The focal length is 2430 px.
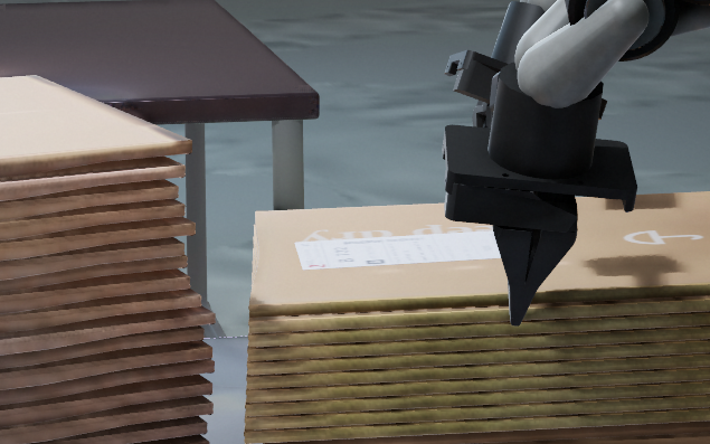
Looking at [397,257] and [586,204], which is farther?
[586,204]

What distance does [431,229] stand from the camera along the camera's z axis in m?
1.549

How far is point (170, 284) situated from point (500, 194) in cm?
19.3

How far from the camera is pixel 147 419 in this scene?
136.4cm

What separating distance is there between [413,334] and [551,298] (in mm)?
81

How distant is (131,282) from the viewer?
1.340 m

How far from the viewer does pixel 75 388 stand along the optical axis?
1349 mm

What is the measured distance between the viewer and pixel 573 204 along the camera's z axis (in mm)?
1314

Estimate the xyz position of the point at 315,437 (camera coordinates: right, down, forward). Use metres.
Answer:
(-0.022, 0.123, 1.389)

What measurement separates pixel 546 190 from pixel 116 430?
280mm

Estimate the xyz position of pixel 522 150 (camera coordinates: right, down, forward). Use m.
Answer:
(0.089, -0.038, 1.292)

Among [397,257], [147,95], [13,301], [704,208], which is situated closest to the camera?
[13,301]

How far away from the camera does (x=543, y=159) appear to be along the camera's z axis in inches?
50.81

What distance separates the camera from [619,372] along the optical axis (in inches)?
54.66

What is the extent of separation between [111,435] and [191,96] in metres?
2.140

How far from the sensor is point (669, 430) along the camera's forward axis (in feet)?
4.599

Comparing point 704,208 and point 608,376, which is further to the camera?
point 704,208
